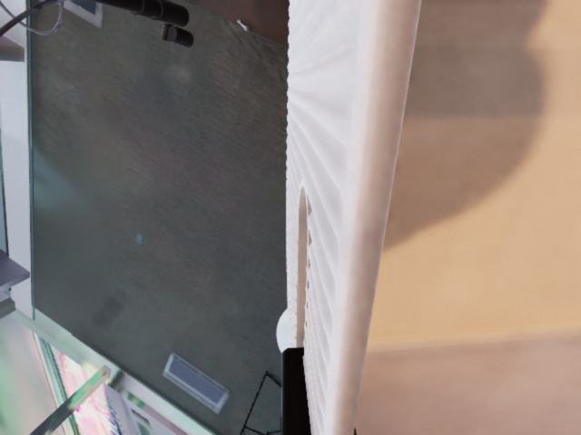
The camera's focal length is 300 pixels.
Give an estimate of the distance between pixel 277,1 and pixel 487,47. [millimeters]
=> About 215 millimeters.
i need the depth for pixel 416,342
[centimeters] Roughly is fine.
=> About 26 centimeters.
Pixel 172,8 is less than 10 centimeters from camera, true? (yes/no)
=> No.
